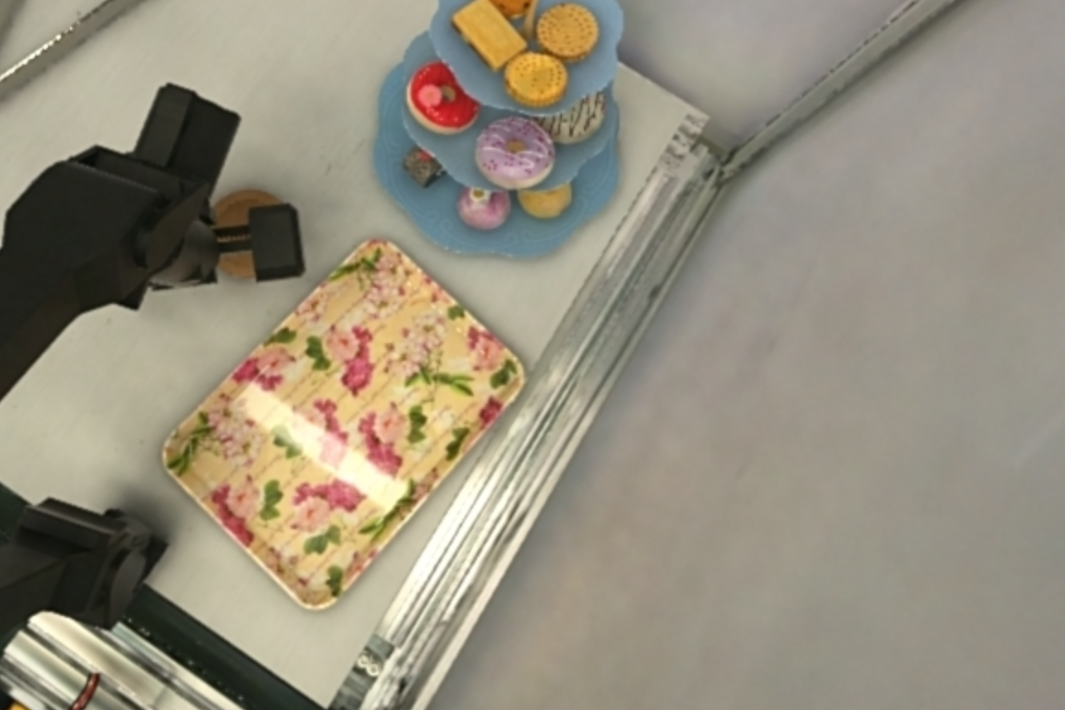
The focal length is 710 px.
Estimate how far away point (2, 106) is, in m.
0.733
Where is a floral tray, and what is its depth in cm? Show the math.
Pixel: (321, 467)
Endpoints: (232, 538), (462, 308)
Apparent size = √((462 - 232)² + (538 - 308)²) = 325 px
True size ≈ 29.9 cm
Distance = focal length × true size / apparent size = 710 × 29.9 / 325 = 65.3 cm
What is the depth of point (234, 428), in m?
0.677
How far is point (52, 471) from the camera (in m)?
0.659
